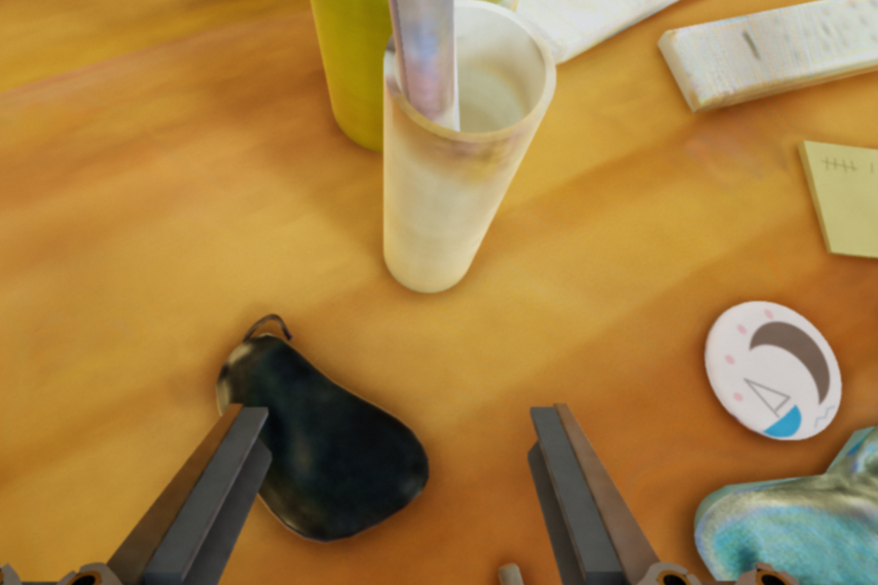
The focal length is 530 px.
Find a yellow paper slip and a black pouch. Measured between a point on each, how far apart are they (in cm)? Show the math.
Yellow paper slip: at (867, 191), depth: about 26.1 cm
Black pouch: at (332, 454), depth: about 18.6 cm
Gap in the image plane: about 26.7 cm
Depth gap = 26.1 - 18.6 = 7.5 cm
Distance = sqrt(gap in the image plane^2 + depth gap^2) = sqrt(26.7^2 + 7.5^2) = 27.7 cm
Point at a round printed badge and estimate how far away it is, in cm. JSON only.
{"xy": [783, 389], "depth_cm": 21.8}
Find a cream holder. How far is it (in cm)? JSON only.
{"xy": [421, 166], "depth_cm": 12.8}
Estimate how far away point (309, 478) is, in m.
0.184
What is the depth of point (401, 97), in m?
0.115
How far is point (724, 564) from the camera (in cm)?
18.7
